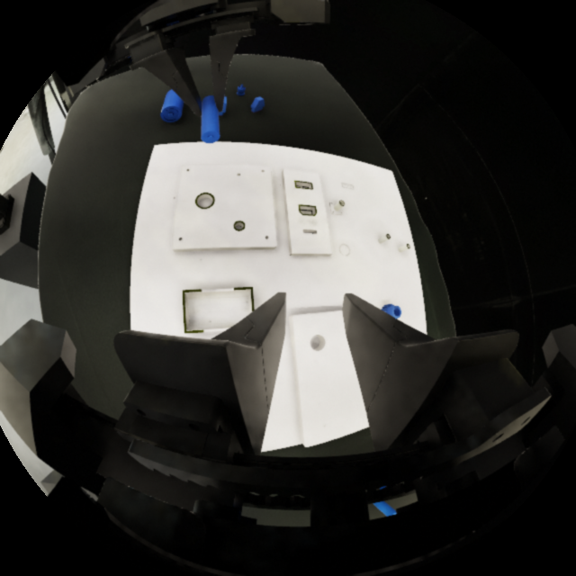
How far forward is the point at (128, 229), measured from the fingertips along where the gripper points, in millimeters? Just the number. 105
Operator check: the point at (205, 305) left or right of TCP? left
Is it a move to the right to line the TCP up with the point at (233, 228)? no
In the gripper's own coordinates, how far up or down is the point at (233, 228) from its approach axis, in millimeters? up: 15
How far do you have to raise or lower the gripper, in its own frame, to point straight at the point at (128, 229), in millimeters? up: 29
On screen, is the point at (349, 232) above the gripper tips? yes
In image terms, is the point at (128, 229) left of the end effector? yes
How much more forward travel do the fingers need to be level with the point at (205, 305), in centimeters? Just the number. 7.9
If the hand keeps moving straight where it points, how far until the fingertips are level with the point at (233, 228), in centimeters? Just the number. 12.6
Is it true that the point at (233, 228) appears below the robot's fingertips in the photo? no
